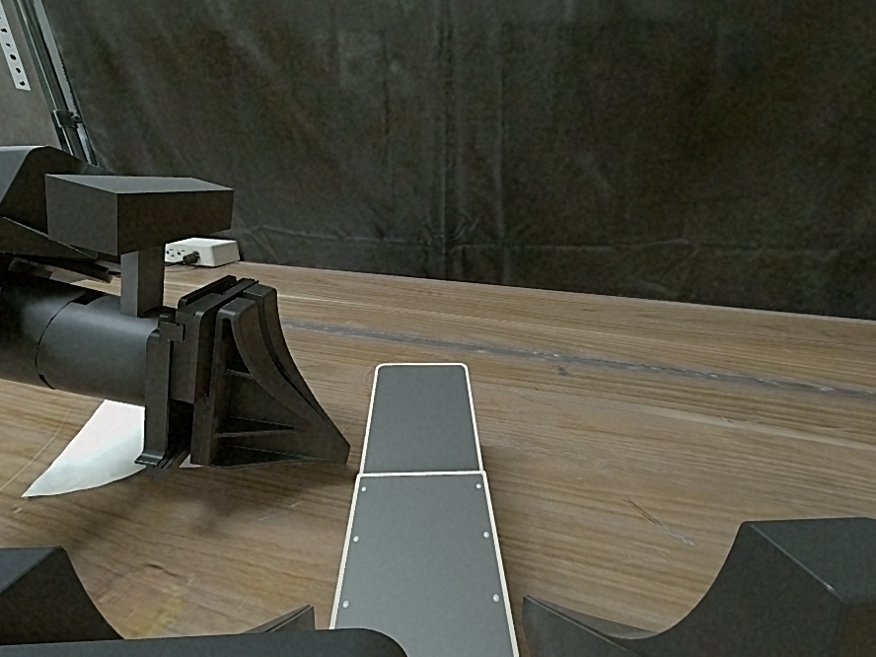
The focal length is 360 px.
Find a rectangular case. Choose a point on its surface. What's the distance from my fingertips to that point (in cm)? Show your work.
Where the fingertips would meet: pixel (420, 611), depth: about 12.5 cm
Rectangular case: pixel (390, 578), depth: about 13.1 cm
Forward = object depth - fingertip depth = 13.1 - 12.5 = 0.6 cm
Right of the fingertips: about -1.1 cm
Down from the fingertips: about -0.8 cm
Total distance = sqrt(forward^2 + right^2 + down^2) = sqrt(0.6^2 + (-1.1)^2 + (-0.8)^2) = 1.5 cm
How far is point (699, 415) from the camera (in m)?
0.318
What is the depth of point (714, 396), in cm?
34.7
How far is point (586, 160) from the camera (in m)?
0.582
